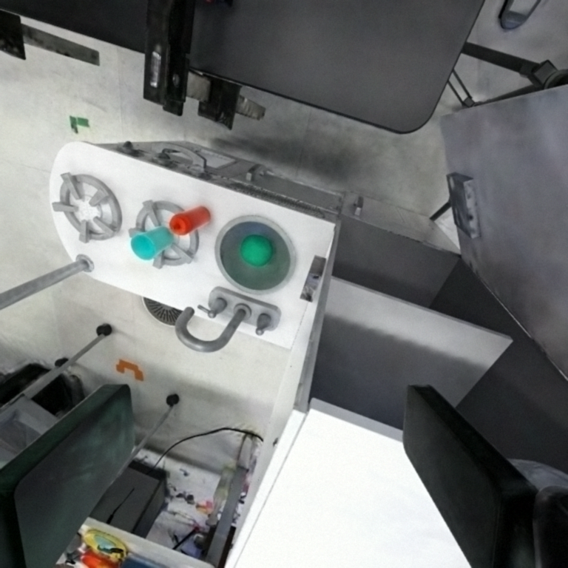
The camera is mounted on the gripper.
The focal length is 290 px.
| tool tip to the faucet spout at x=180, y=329 along axis | 38 centimeters |
| sideways move to the faucet spout | left: 17 centimeters |
| planar fingertip move to pixel x=340, y=540 | right: 5 centimeters, down: 19 centimeters |
| hand lateral shift for pixel x=363, y=567 | right: 7 centimeters |
| claw alignment to pixel x=504, y=242 | right: 27 centimeters, up: 4 centimeters |
| wrist-cam vertical offset from the tool axis to pixel x=363, y=567 | down: 23 centimeters |
| pixel x=504, y=242 distance from lens | 34 centimeters |
